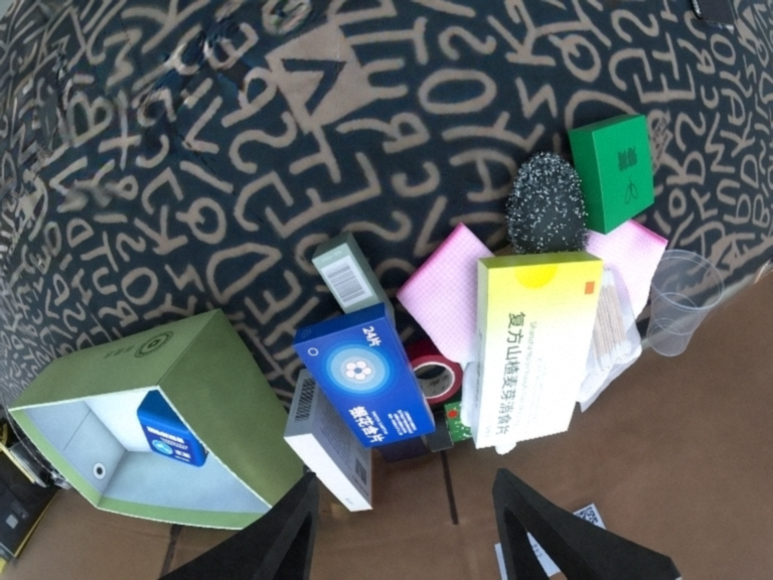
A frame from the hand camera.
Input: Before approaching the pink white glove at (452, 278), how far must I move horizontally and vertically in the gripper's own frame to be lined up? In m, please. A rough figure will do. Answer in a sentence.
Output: In the gripper's own frame, pointing the fingers straight at the pink white glove at (452, 278) calls for a shift of 0.03 metres to the right and 0.06 metres up.
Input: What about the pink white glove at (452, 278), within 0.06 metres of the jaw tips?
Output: no
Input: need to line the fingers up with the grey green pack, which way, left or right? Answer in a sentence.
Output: In the photo, the grey green pack is found to the left of the gripper.
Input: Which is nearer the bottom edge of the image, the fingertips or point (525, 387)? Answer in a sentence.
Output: The fingertips are nearer the bottom of the image than point (525, 387).
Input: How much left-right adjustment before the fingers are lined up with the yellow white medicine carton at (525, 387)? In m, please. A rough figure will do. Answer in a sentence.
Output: To line the gripper up with the yellow white medicine carton at (525, 387), it needs to move 0.07 metres to the right.
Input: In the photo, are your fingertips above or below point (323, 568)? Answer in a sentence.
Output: The fingertips appear above point (323, 568) in the photo.
